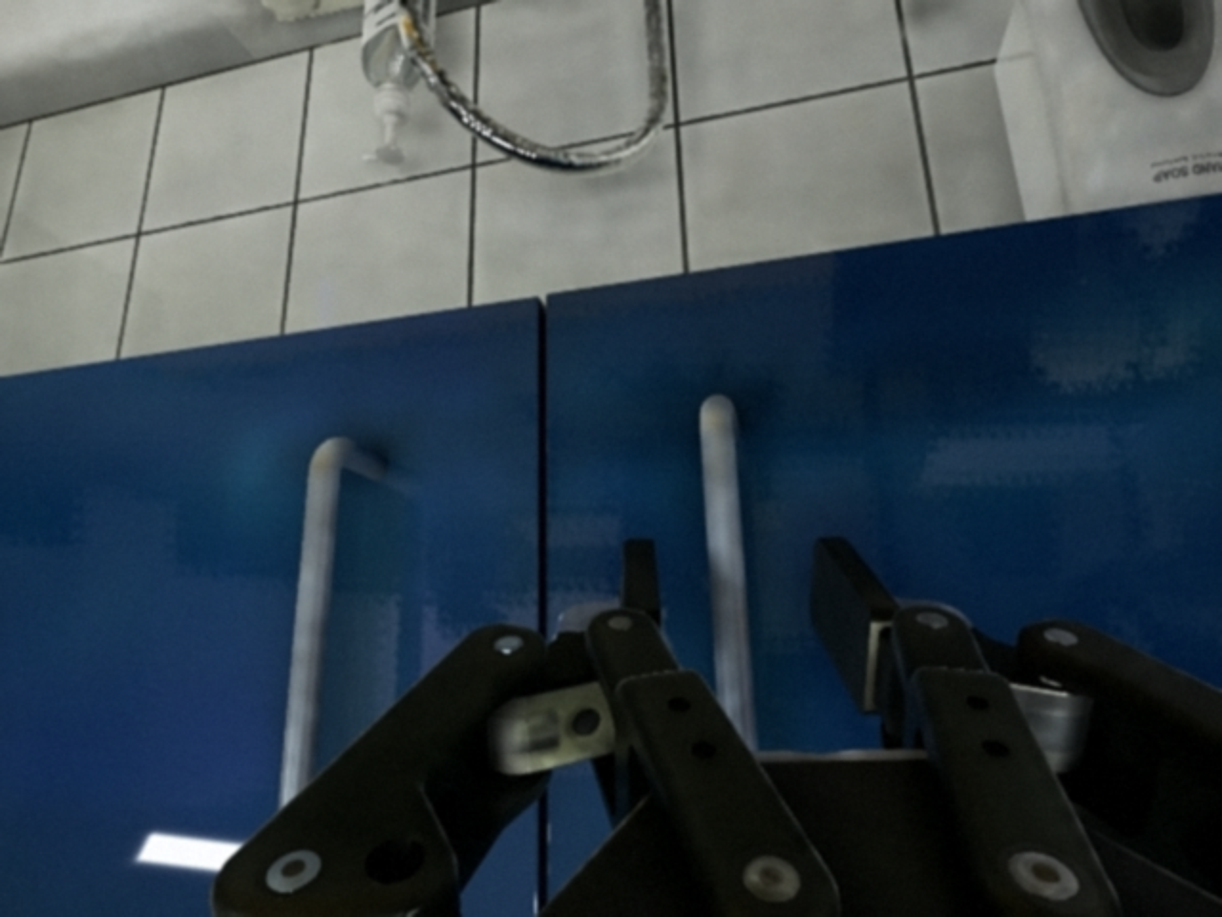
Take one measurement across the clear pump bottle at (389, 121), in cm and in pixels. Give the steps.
Actual span ≈ 7.3 cm
Edge pixels: (383, 162), (396, 84)
Span in the image = sqrt((396 - 383)^2 + (162 - 84)^2) = 79 px
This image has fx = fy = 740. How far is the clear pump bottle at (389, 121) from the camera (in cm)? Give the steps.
Distance from the camera = focal length * actual span / span in the image = 740 * 7.3 / 79 = 68.4 cm
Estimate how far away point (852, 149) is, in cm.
62.6
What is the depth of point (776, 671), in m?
0.18
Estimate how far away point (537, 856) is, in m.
0.19
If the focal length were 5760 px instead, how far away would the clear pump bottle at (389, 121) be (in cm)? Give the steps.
Distance from the camera = focal length * actual span / span in the image = 5760 * 7.3 / 79 = 532.3 cm
